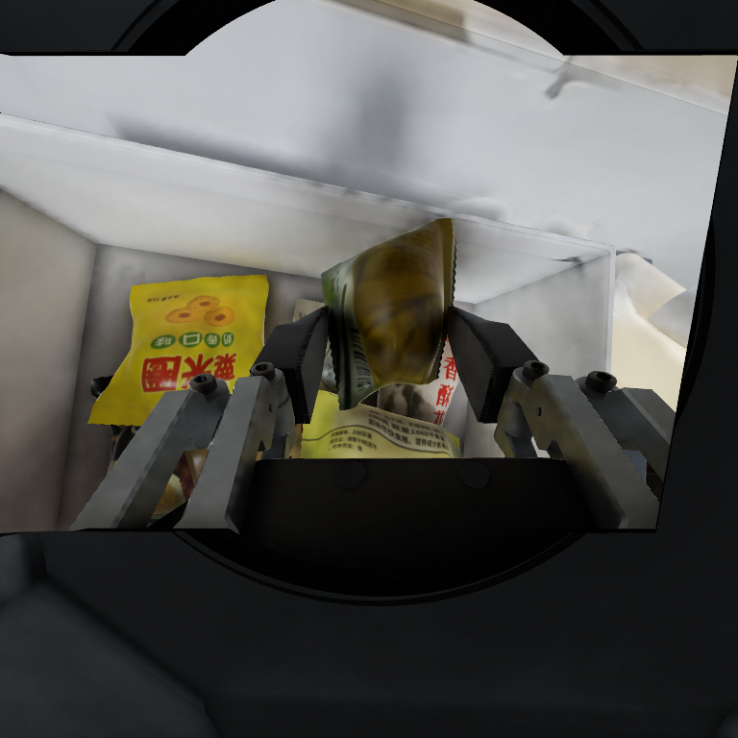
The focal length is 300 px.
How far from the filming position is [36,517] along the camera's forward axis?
0.593ft

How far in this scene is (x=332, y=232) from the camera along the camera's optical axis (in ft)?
0.498

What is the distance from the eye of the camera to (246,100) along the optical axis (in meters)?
0.180

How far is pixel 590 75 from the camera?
0.151 meters

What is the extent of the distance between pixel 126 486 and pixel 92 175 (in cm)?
15.3

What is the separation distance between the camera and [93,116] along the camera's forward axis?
0.658ft

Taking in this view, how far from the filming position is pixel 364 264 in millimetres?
108

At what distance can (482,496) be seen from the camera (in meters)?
0.045

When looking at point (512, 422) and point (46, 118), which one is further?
point (46, 118)

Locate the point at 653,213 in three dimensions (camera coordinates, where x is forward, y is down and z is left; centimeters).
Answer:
(24.8, -12.9, -23.7)

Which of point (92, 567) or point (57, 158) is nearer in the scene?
point (92, 567)

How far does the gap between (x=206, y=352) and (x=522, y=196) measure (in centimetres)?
26.4

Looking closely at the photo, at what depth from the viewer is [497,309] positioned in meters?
0.222

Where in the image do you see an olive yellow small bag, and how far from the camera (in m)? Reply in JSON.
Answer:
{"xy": [391, 308], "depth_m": 0.099}

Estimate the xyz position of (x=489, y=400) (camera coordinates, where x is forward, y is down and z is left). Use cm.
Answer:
(8.3, 0.9, -3.4)

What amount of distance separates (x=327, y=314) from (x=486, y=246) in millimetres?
88

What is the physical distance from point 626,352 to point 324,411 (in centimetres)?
19.5

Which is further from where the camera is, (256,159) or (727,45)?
(256,159)
